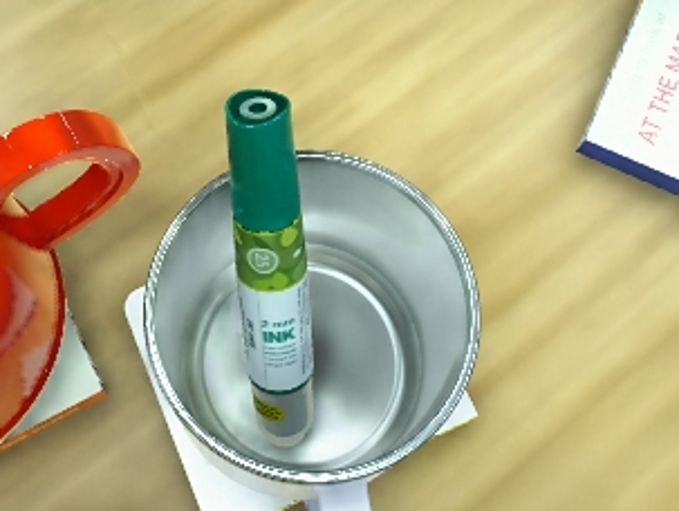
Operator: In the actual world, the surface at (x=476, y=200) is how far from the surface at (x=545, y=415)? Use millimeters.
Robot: 84 mm
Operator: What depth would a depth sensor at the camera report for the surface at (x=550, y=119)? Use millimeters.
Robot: 400 mm
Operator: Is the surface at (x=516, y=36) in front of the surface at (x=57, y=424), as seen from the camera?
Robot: no
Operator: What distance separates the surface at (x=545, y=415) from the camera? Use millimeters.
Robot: 368 mm
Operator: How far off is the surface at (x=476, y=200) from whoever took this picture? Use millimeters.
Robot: 389 mm
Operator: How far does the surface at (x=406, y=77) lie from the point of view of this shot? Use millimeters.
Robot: 401 mm
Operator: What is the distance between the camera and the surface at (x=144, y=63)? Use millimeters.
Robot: 394 mm
